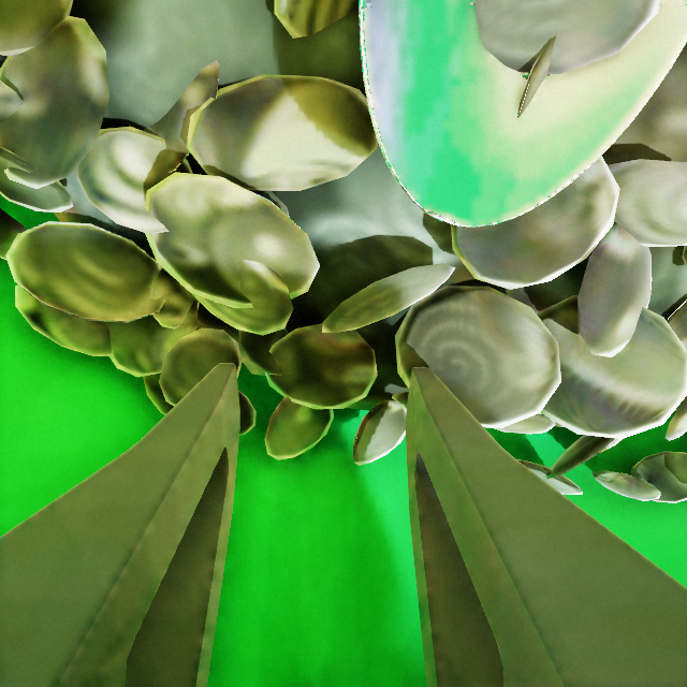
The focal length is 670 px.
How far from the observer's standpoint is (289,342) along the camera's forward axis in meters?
0.119

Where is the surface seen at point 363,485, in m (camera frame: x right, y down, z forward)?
(0.004, 0.031, 0.147)

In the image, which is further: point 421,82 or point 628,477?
point 628,477

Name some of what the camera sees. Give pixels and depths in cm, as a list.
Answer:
- metal spoon (465, 89): 7.4 cm
- dark disc (324, 359): 12.3 cm

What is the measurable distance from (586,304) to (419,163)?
0.143 feet

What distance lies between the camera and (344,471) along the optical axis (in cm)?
14.8

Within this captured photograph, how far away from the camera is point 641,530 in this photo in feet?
0.463

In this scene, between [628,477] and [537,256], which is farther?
[628,477]

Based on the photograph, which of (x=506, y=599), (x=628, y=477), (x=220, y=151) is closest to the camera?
(x=506, y=599)

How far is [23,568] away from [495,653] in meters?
0.067

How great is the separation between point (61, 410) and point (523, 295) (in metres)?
0.089

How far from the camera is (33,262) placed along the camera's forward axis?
110mm

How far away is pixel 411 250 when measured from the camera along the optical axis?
4.29 inches

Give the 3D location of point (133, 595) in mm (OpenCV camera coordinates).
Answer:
(-20, 24, 63)

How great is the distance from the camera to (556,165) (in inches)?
2.92

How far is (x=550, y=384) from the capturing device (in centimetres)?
10.9

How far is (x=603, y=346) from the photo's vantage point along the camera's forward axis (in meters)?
0.106

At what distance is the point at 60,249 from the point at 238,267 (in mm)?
32
